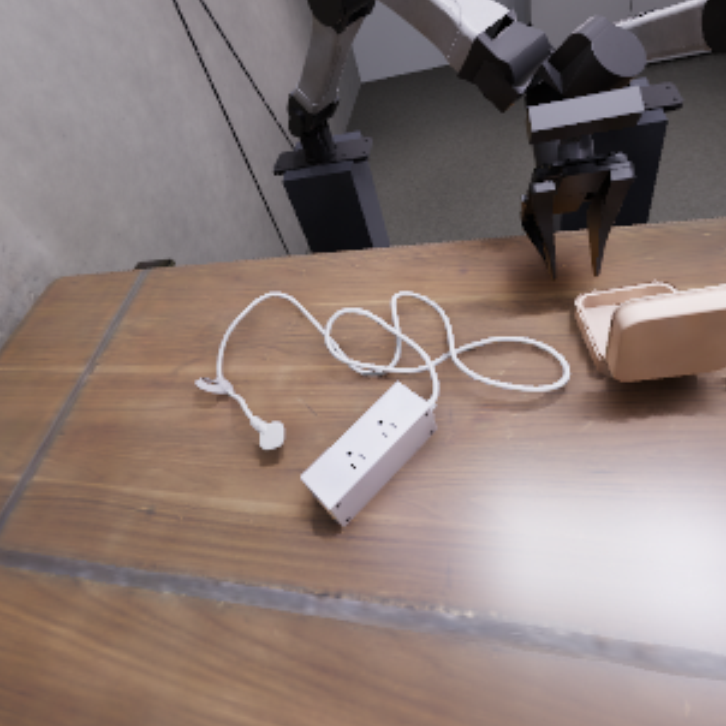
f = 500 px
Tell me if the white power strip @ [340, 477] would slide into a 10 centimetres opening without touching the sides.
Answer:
yep
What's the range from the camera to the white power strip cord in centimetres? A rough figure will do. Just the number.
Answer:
54
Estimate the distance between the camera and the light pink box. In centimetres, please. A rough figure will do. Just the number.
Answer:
42
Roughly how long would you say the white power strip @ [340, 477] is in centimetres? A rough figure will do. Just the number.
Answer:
14
